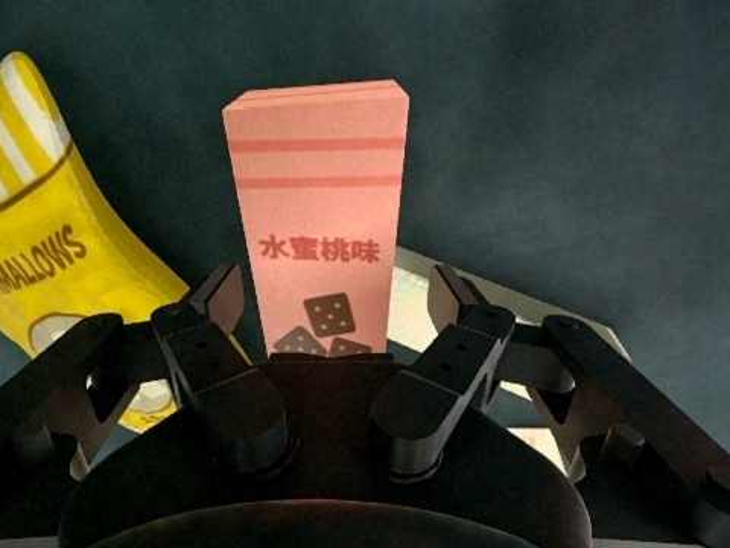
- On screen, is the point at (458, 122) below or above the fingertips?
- above
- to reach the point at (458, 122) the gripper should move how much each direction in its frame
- right 5.2 cm, up 6.3 cm and forward 2.2 cm
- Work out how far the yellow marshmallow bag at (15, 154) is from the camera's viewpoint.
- 16.5 cm
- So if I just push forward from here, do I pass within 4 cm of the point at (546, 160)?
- no
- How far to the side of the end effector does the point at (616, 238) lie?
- right 12.8 cm
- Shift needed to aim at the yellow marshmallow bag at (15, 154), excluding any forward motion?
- left 14.9 cm and up 4.9 cm
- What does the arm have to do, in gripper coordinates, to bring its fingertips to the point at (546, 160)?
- right 9.0 cm, up 4.8 cm and forward 1.8 cm
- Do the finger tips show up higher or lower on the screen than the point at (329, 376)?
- higher
